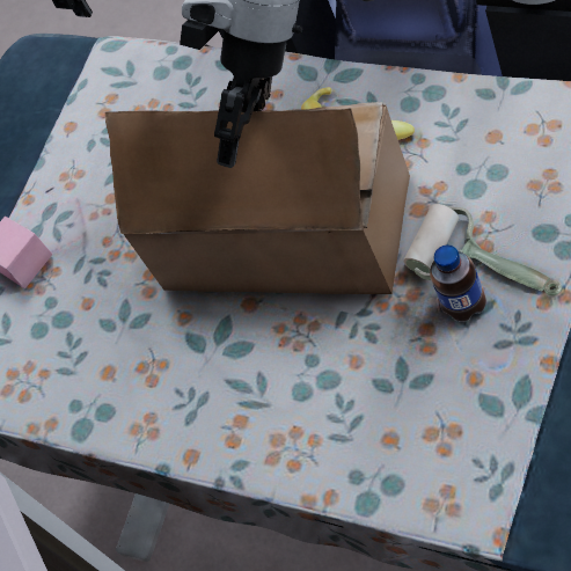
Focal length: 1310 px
(1) I need to know if the lint roller at (424, 240) is closer than 0.97 m to the camera. True or false?
Solution: False
(2) Could you work out the distance between the spot at (262, 298) and the brown cardboard box at (291, 180)?
Solution: 0.25 m
(3) Depth estimate for the spot at (468, 327), please.
Solution: 1.72 m
